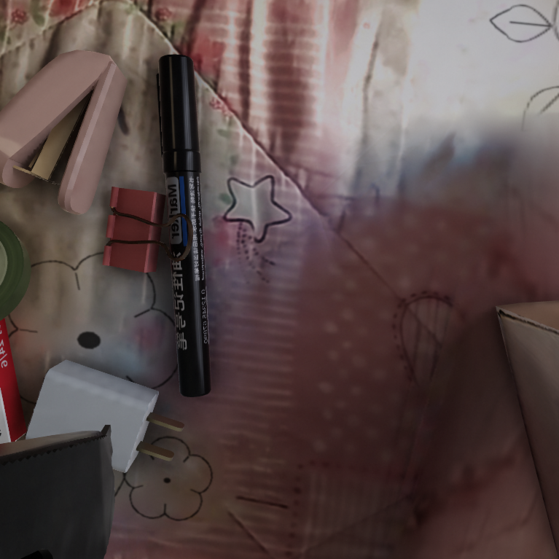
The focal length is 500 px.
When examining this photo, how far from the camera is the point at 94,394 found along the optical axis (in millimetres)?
196

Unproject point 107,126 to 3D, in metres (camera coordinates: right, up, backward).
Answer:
(-0.068, 0.061, -0.198)

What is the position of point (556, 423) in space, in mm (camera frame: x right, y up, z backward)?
(104, -54, -188)

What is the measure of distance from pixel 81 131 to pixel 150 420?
11.6 cm

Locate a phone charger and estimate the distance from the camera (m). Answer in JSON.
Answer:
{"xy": [76, 388], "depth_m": 0.196}

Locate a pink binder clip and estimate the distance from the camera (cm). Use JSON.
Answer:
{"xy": [140, 243], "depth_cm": 20.1}

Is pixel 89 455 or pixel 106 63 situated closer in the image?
pixel 89 455

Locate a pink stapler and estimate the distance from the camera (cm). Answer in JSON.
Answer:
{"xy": [70, 104], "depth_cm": 18.5}

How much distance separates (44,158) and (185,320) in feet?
0.266

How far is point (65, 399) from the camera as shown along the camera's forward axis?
0.196 m

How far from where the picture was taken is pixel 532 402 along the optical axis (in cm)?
20.6

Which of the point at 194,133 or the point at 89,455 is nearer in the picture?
the point at 89,455

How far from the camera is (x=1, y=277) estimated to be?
19.5 centimetres

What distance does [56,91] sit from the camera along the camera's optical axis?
185mm

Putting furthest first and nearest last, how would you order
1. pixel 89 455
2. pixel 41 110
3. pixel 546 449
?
pixel 546 449 → pixel 41 110 → pixel 89 455

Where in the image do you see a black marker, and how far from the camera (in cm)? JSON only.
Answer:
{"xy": [189, 319], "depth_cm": 20.1}

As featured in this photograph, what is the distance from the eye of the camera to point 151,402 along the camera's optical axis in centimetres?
20.4

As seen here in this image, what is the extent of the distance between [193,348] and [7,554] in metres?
0.157

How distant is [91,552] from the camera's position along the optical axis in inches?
2.52

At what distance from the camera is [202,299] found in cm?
20.4

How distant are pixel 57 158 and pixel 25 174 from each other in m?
0.022
